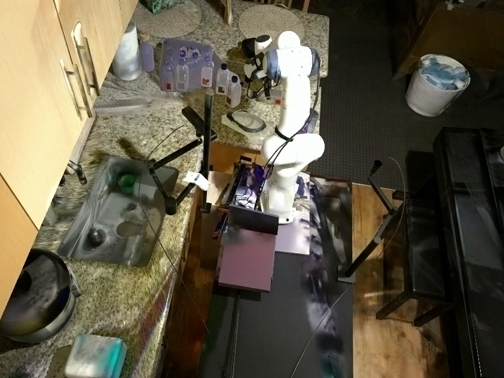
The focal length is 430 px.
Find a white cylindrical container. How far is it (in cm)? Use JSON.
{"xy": [439, 74], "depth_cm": 337.1}
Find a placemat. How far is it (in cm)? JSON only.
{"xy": [181, 15], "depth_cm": 238.4}
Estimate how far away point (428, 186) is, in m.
2.917
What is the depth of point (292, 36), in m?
1.612
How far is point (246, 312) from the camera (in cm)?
171.6
